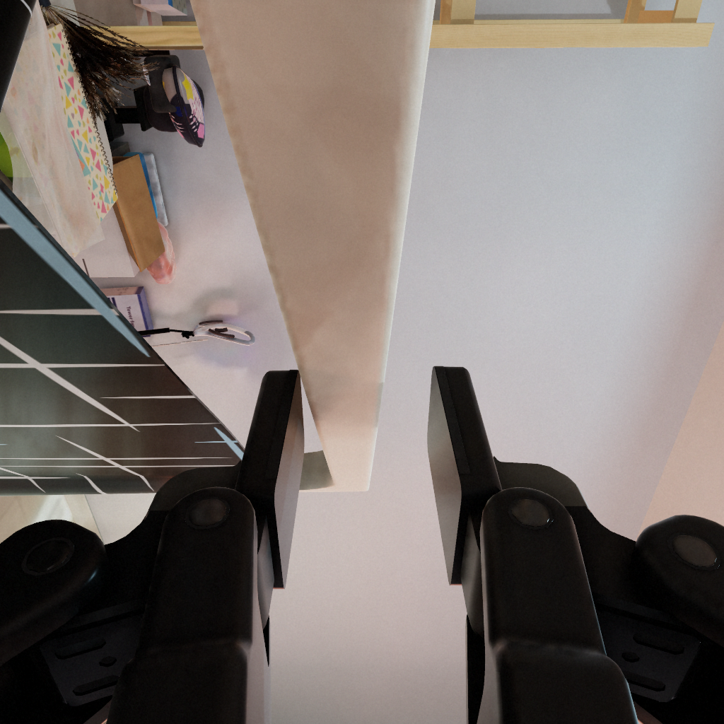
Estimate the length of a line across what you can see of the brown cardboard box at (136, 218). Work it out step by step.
Real span ≈ 29.0 cm
Edges: (119, 156), (149, 265)
Span in the image = √((149 − 119)² + (265 − 156)²) = 113 px
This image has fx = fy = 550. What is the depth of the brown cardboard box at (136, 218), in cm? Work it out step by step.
Distance = focal length × real span / span in the image = 550 × 29.0 / 113 = 141.2 cm
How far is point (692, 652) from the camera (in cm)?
6.5
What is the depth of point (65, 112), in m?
0.914
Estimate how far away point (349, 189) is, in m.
0.043
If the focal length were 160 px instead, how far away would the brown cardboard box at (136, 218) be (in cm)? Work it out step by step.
Distance = focal length × real span / span in the image = 160 × 29.0 / 113 = 41.1 cm
